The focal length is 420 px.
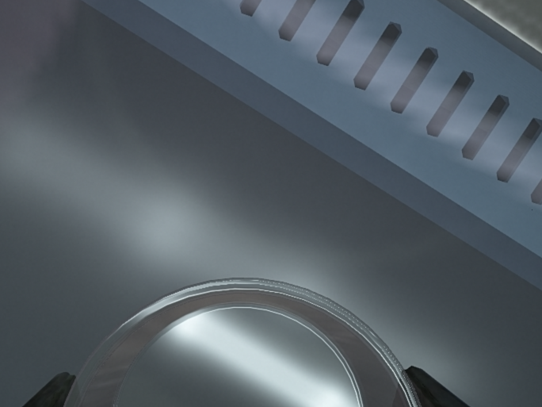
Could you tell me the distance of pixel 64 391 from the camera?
0.083 metres

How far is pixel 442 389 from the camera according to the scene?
3.49 inches

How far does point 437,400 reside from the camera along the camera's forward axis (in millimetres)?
86

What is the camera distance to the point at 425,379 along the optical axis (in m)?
0.093

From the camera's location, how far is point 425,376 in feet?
0.309

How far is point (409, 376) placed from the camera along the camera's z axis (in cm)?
9.6

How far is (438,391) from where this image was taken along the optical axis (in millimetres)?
88
